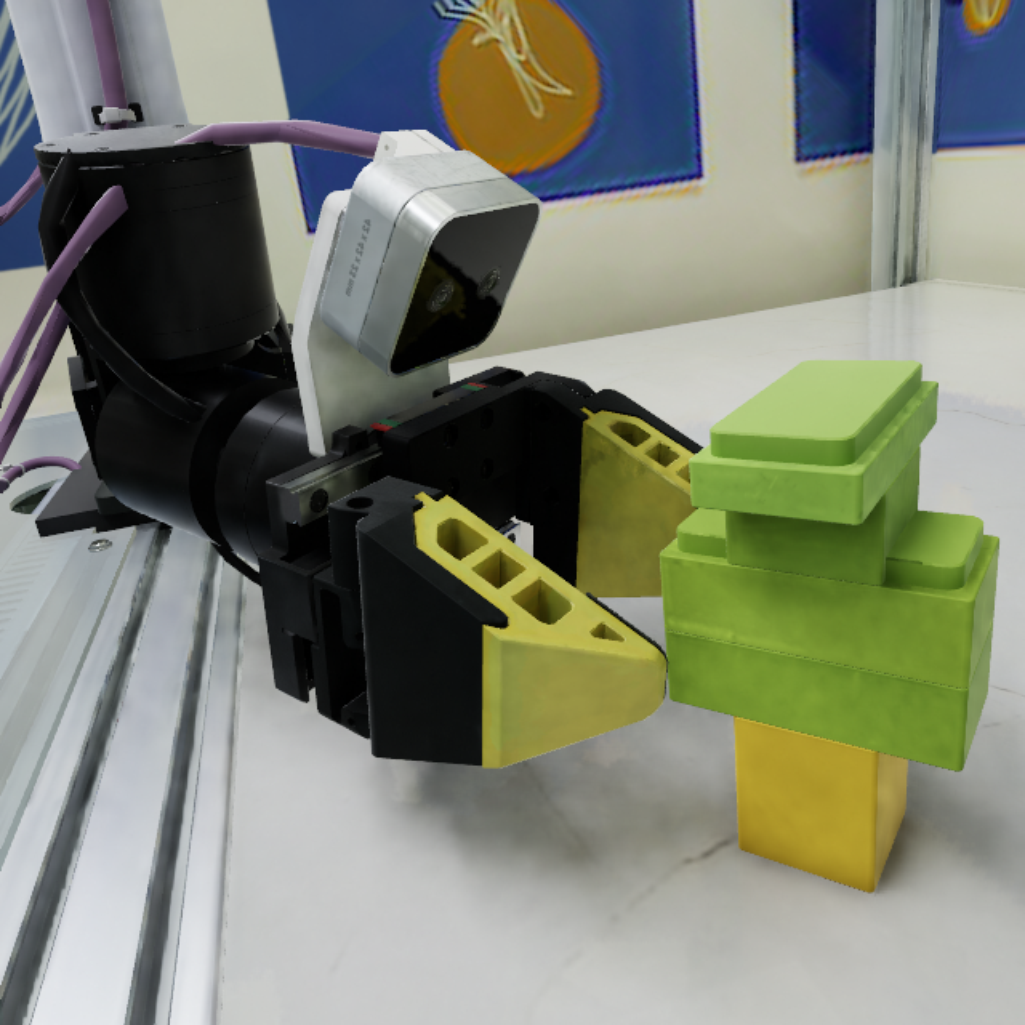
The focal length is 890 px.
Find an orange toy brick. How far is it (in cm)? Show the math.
Location: (820, 803)
Endpoints: (737, 788), (898, 828)
Size in pixels = √((898 - 737)² + (828 - 788)²) = 166 px
Physical size ≈ 3.9 cm
Depth = focal length · physical size / size in pixels = 890 · 3.9 / 166 = 20.9 cm
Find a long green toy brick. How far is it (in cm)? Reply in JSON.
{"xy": [916, 599], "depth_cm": 16.9}
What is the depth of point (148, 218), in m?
0.233
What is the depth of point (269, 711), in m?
0.302
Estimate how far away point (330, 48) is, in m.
0.811
